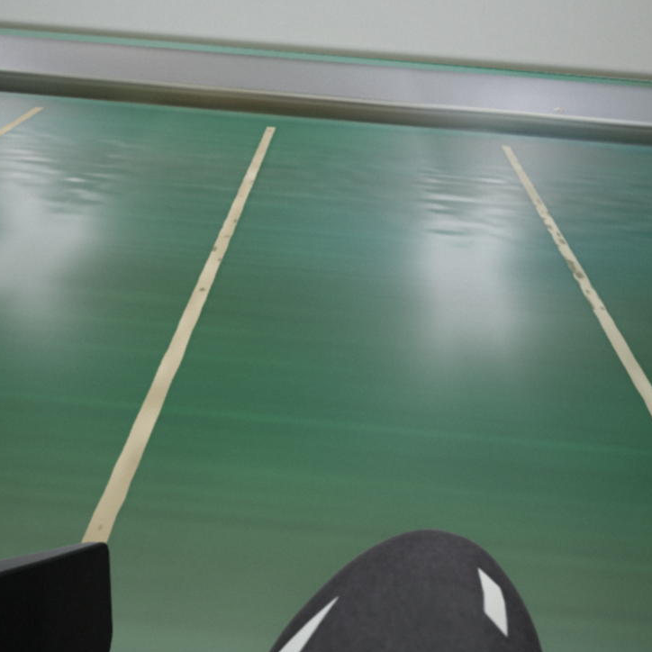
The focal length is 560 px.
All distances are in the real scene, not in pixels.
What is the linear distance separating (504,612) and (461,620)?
14mm

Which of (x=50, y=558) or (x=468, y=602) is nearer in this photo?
(x=50, y=558)

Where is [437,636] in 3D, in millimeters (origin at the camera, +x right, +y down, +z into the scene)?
(31, 87, 156)

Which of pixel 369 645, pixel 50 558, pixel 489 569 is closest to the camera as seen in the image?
pixel 50 558

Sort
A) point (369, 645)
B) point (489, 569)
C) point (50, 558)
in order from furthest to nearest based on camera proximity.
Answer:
point (489, 569)
point (369, 645)
point (50, 558)

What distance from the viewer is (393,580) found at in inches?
6.58

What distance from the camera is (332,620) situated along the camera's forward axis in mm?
161

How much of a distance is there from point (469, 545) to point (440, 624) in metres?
0.03

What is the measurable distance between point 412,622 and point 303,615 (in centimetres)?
3.3

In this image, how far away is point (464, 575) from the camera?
0.17 meters

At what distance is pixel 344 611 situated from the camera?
16.2cm

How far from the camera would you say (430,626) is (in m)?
0.16

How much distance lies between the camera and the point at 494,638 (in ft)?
0.52

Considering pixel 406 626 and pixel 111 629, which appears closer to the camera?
pixel 111 629

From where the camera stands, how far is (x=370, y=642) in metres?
0.15

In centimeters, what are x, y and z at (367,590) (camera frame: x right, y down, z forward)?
(1.2, 7.9, 16.6)

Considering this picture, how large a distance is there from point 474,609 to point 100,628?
0.12 metres

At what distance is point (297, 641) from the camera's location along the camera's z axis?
16.0 centimetres

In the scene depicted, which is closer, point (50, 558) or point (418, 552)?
point (50, 558)

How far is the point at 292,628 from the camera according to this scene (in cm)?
16.7

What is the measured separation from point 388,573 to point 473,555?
0.03 m

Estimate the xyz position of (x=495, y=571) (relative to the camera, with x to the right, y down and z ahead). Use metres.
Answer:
(0.054, 0.078, 0.176)

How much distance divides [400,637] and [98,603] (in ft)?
0.37
